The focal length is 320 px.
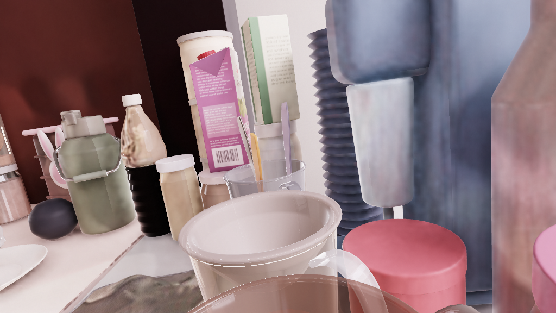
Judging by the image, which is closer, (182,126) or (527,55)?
(527,55)

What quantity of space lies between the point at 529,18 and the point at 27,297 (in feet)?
2.081

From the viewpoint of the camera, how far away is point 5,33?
0.851 m

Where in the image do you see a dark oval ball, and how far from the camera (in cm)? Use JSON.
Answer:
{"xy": [58, 217], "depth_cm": 61.2}

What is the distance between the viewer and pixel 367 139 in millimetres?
285

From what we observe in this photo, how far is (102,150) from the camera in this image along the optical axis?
604mm

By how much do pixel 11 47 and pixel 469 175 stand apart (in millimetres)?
1107

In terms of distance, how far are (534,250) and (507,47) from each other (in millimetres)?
193

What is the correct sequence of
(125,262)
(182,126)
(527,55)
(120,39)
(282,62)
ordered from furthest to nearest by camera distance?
(120,39), (182,126), (125,262), (282,62), (527,55)

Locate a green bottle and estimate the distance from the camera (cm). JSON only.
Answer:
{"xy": [103, 163], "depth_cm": 60.5}

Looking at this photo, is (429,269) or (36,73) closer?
(429,269)

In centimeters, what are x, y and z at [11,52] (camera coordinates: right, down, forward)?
(-72.4, -28.2, 86.1)

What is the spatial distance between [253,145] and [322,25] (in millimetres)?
814

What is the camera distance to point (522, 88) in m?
0.176

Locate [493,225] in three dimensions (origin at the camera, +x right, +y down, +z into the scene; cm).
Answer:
(14.9, 4.8, 22.0)

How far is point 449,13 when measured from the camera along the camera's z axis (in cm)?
23.9

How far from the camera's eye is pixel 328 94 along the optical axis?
40.9 centimetres

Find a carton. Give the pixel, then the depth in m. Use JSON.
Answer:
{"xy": [270, 50], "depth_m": 0.453}

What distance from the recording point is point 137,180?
1.788 feet

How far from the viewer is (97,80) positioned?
0.863m
